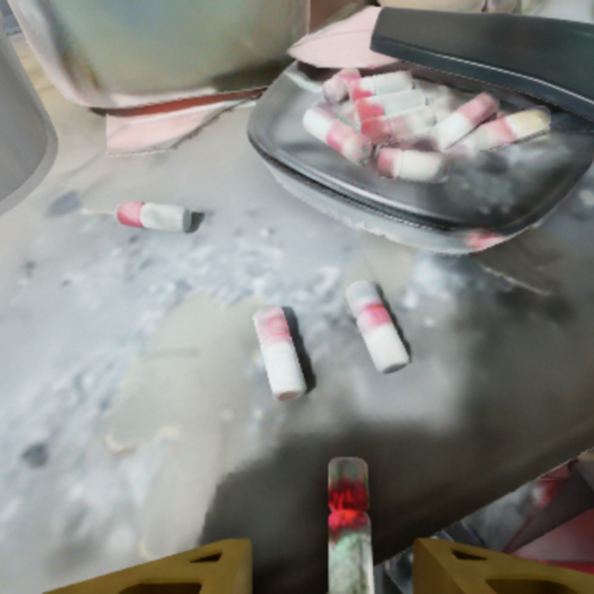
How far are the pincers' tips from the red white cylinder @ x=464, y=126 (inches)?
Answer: roughly 4.8 inches
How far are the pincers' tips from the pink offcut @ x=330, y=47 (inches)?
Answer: roughly 6.5 inches
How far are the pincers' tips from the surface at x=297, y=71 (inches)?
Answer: roughly 6.5 inches
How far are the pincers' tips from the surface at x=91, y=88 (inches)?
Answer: roughly 6.7 inches
